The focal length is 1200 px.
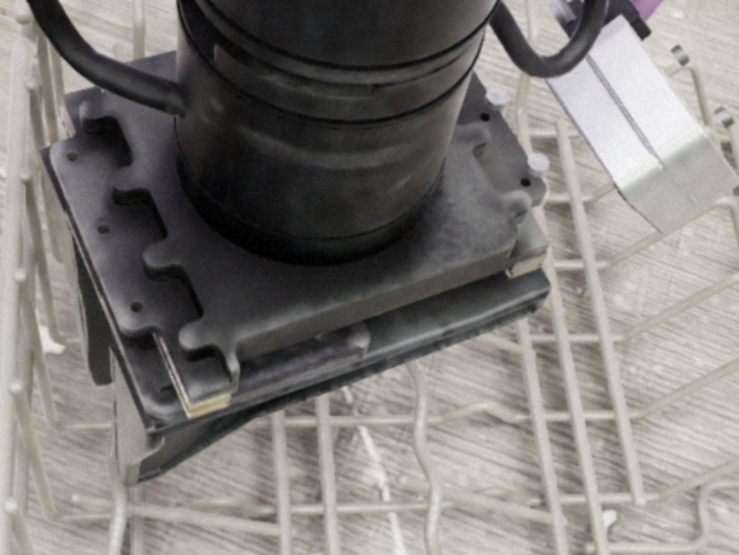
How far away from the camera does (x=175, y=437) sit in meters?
0.31

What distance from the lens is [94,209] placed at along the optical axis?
0.26m

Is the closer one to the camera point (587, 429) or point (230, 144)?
point (230, 144)

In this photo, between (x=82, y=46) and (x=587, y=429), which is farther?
(x=587, y=429)

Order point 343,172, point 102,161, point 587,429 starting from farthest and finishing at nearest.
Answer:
point 587,429
point 102,161
point 343,172

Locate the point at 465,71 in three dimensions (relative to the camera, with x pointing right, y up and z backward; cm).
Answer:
(1.8, 3.7, -21.9)

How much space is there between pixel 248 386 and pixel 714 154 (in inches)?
4.73

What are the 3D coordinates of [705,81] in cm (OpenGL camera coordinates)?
(13.7, 8.0, -49.2)

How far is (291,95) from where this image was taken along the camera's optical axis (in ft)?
0.67

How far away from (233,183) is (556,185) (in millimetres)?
243

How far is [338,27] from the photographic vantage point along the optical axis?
190mm

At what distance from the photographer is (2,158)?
429 millimetres

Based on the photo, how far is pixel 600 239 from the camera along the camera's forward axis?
0.45 metres

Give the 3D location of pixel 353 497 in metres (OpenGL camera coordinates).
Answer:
(-0.005, -0.070, -0.381)

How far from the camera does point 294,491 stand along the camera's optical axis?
0.38 metres

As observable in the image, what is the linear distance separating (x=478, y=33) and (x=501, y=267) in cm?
7.0

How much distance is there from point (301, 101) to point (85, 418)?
208mm

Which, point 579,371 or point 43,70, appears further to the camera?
point 579,371

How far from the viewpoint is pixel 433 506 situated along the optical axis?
0.33 metres

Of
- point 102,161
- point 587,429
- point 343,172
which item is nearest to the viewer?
point 343,172

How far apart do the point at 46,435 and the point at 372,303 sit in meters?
0.17

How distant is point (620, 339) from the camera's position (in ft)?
1.36

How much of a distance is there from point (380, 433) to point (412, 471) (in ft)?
0.05
